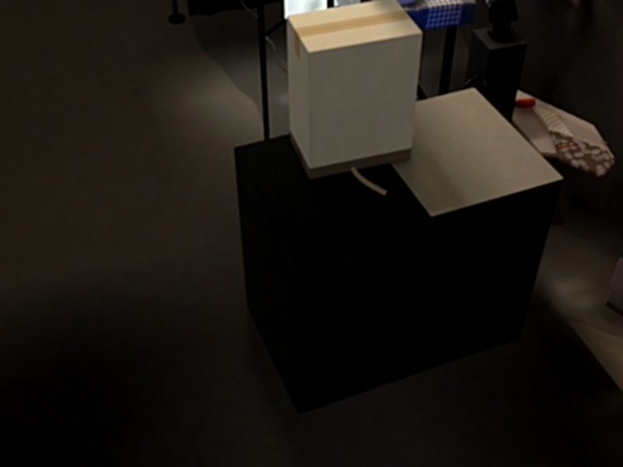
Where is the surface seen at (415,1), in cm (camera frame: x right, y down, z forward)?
(38.7, -86.2, 307.0)

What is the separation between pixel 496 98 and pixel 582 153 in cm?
36.3

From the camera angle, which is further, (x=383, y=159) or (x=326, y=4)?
(x=326, y=4)

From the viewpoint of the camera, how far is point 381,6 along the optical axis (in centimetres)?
224.2

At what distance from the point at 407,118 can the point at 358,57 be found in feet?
0.90

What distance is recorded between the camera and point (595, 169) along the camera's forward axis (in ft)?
9.46

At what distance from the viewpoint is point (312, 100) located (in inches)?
85.68

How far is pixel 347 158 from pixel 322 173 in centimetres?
8.3

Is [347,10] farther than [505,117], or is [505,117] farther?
[505,117]

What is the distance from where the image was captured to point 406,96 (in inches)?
89.08

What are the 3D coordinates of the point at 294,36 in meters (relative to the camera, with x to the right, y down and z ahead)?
(-0.046, -0.518, 2.180)

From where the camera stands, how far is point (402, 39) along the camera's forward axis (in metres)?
2.13

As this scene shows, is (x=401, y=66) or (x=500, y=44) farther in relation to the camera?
(x=500, y=44)

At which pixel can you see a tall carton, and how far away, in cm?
(332,75), 214.3 cm

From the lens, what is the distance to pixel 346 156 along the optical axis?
234.1cm

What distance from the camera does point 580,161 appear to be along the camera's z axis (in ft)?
9.57

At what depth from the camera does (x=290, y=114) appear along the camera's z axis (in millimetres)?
2413

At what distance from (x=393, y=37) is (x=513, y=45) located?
88.0cm
